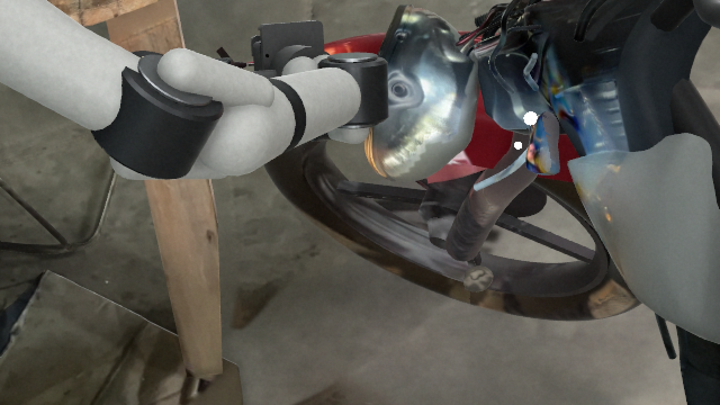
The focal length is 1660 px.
The camera sees the surface at (98, 111) at a depth of 1.25 meters.
Measured in 3D, the distance from the surface at (588, 64) to the surface at (78, 2) is 0.56 meters.
From the viewpoint of this photo, the surface at (78, 2) is 1.82 meters away.
The Euclidean distance from the surface at (614, 227) to the surface at (483, 114) measures 0.31 meters.
